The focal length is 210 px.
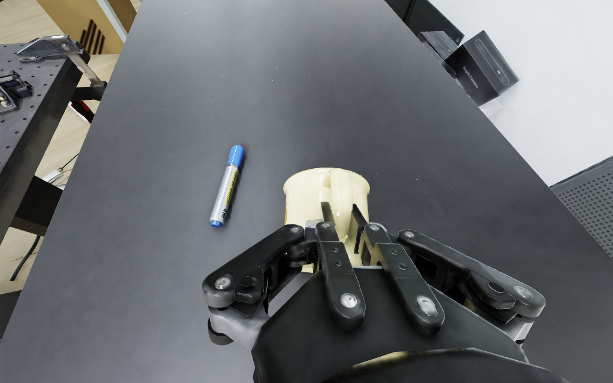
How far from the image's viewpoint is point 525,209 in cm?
30.2

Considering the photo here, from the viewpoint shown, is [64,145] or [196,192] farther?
[64,145]

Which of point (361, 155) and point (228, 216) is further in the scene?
point (361, 155)

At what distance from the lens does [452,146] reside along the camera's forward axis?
1.169ft

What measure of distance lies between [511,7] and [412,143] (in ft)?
2.570

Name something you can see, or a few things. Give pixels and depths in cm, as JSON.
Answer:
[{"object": "small black box", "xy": [488, 81], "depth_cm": 66.2}]

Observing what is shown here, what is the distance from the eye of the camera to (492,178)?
327 mm

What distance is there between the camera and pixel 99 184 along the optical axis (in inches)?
11.47

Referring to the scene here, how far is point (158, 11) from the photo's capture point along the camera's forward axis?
1.795 feet

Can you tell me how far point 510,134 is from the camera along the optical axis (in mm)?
729

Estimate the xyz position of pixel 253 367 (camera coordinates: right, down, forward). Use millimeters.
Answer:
(-51, 169, 202)

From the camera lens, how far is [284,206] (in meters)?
0.287

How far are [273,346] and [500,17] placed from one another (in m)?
1.139

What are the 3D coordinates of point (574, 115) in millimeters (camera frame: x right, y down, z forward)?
(724, -204, 567)

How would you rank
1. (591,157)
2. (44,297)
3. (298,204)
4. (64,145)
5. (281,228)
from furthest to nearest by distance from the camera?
(64,145) > (591,157) > (44,297) > (298,204) > (281,228)

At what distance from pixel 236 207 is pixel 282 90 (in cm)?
25.9

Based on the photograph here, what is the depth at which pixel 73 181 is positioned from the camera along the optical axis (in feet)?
0.957

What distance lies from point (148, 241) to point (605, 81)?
39.59 inches
